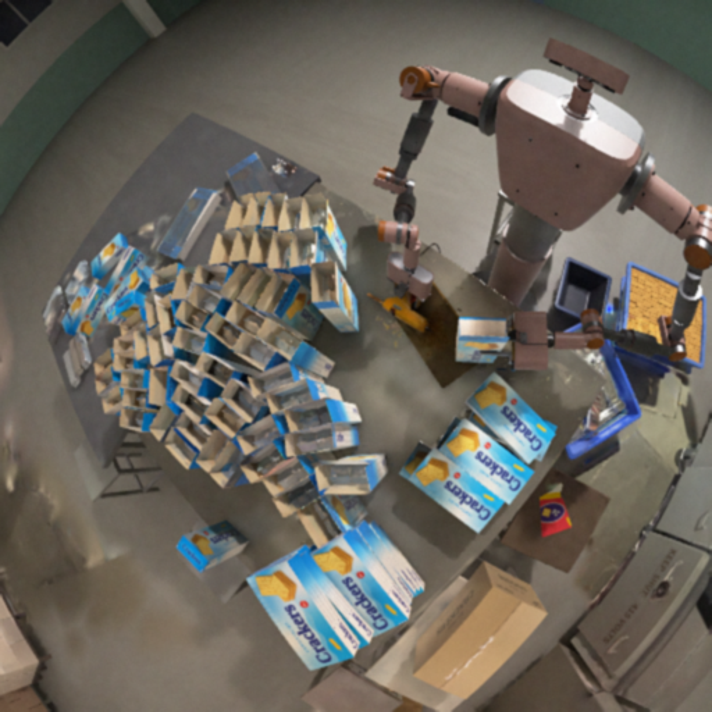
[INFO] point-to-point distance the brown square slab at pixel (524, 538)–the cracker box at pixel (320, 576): 81.8 centimeters
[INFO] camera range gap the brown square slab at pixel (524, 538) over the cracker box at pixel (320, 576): 40.8 centimeters
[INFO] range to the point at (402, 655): 104.2 centimeters
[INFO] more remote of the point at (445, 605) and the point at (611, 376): The point at (611, 376)
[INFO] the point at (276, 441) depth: 82.3 centimeters
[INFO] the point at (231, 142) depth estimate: 149.3 centimeters
